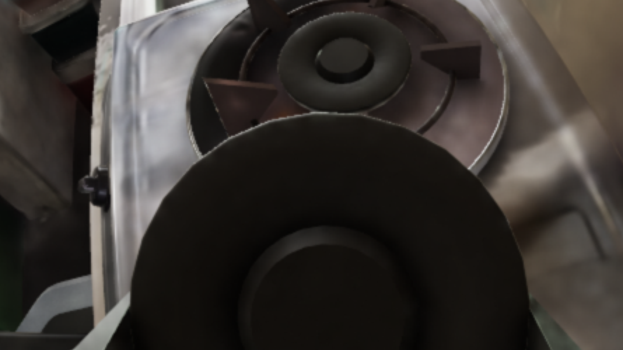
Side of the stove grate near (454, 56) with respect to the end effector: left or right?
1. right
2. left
1.
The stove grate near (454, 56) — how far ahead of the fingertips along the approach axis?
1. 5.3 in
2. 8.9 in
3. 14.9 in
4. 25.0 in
2.
